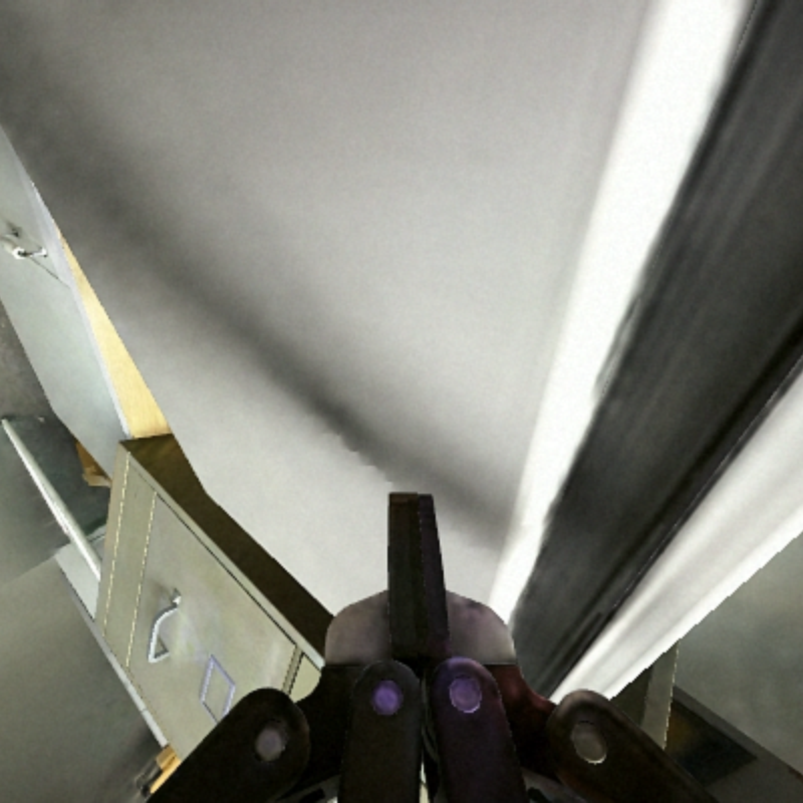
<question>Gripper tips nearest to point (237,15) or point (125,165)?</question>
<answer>That's point (237,15).</answer>
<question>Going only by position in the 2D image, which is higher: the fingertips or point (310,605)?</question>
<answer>In the 2D image, the fingertips appear higher than point (310,605).</answer>
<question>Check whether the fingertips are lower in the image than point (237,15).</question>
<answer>Yes.</answer>
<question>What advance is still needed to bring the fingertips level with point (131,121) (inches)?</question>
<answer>Around 2.7 inches to go.</answer>
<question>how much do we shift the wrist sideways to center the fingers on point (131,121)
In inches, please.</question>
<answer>Roughly 2.9 inches to the left for point (131,121).</answer>
